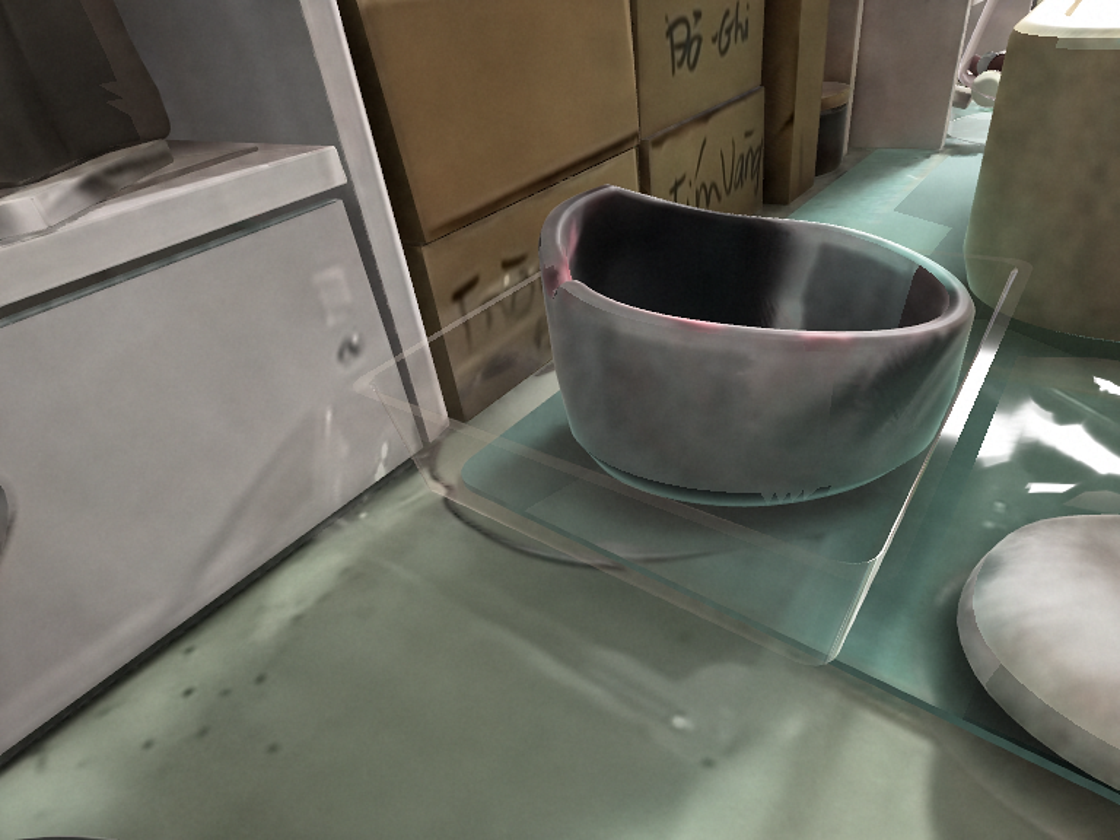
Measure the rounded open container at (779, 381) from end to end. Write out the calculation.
Actual size ≈ 7.7 cm
Endpoints: (548, 325), (950, 398)
Size in the image = sqrt((950 - 548)^2 + (398 - 325)^2) = 409 px
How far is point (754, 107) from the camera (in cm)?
27.2
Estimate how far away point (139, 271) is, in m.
0.110
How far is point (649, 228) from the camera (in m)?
0.164
